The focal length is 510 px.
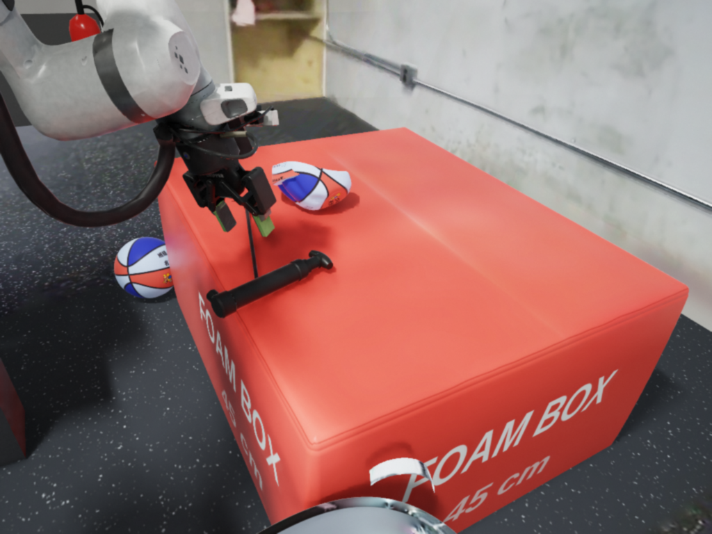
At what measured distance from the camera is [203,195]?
0.781m

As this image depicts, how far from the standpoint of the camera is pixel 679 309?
0.909 m

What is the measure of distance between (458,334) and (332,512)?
0.984ft

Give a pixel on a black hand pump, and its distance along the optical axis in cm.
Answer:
[251, 293], 76.8 cm

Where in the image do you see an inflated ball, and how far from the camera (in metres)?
(141,274), 1.373 metres

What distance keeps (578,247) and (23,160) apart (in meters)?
0.906

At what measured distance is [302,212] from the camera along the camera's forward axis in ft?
3.448

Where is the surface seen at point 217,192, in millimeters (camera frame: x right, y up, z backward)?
(-199, 108, -735)

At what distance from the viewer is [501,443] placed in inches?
32.29

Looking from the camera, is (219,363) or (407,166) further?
(407,166)

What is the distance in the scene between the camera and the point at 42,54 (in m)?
0.515

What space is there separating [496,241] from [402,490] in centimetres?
49.6

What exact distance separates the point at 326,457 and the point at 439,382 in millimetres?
176

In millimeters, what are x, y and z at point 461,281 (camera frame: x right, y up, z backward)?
(180, -24, -872)

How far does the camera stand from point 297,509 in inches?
27.12

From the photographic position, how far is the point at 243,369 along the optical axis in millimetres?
810

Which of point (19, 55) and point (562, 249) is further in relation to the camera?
point (562, 249)

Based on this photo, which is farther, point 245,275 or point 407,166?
point 407,166

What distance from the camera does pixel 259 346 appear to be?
2.352ft
